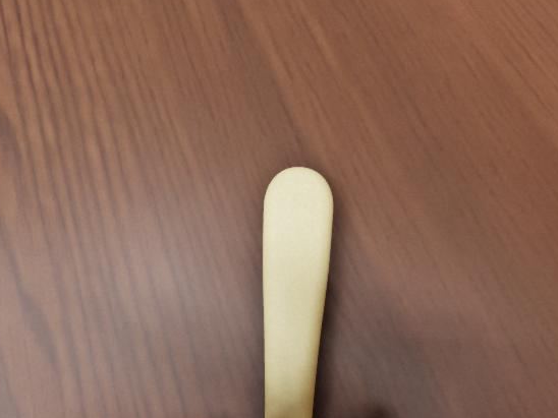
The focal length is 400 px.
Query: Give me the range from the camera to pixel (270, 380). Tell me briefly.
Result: Maybe 11.0 centimetres.
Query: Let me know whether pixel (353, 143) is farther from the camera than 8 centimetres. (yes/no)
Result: Yes.
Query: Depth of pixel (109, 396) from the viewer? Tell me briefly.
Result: Roughly 11.7 centimetres.
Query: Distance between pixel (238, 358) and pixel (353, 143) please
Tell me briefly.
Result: About 8.2 centimetres, straight-line.
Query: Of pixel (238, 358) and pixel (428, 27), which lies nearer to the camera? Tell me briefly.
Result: I'd say pixel (238, 358).
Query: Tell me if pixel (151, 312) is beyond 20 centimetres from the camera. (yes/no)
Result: No.
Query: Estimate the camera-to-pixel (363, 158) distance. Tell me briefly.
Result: 14.1 centimetres or so.
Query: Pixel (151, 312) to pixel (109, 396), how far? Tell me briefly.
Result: The distance is about 2.4 centimetres.
